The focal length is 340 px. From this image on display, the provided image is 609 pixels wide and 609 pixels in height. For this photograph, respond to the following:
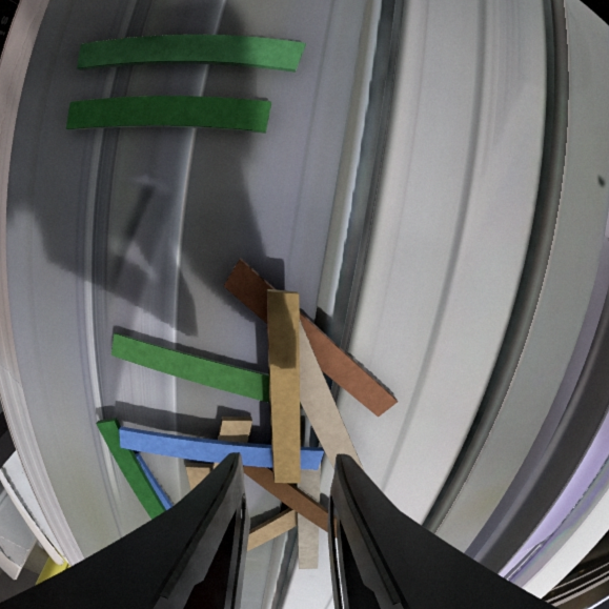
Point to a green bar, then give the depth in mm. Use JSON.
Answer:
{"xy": [120, 349], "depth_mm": 119}

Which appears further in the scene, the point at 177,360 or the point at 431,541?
the point at 177,360

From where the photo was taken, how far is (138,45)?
89mm

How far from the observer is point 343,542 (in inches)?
2.88

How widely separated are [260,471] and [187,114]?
0.467ft

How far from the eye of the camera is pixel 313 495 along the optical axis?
5.65 inches

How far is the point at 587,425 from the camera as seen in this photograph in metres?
0.141

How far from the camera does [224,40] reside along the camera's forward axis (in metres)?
0.092

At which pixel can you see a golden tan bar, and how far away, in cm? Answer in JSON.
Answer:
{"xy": [286, 421], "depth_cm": 12.3}

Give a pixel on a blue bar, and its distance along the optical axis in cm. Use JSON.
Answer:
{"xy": [264, 453], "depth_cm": 13.1}

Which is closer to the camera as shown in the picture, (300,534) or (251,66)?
(251,66)

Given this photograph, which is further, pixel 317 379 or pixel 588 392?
pixel 588 392

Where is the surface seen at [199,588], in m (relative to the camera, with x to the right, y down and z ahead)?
(-0.026, 0.069, 0.061)

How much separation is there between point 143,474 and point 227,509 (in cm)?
9.8

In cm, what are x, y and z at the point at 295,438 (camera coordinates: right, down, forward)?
(-0.4, 5.1, 12.6)

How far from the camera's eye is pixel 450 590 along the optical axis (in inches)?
1.25

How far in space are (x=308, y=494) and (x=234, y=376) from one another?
2.76 inches

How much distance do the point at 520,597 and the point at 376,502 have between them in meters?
0.038

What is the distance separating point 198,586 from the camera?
62mm

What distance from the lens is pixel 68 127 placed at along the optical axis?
0.310 ft
